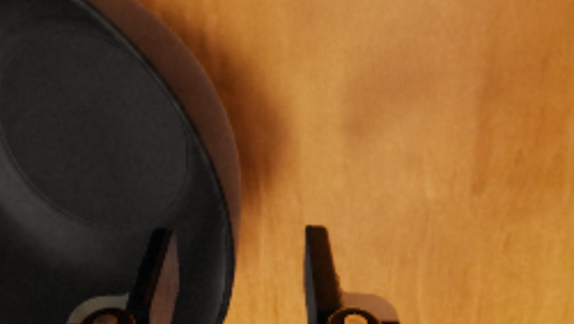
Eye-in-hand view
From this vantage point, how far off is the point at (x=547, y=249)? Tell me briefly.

The point at (x=547, y=249) sits 194 millimeters from the camera.

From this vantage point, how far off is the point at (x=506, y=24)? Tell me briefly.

The point at (x=506, y=24) sits 163 millimeters from the camera.

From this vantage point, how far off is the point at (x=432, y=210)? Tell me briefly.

The point at (x=432, y=210) sits 197 millimeters from the camera.

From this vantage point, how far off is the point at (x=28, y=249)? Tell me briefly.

The point at (x=28, y=249) sits 239 millimeters from the camera.

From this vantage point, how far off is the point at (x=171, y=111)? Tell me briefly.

The point at (x=171, y=111) sits 202 millimeters from the camera.

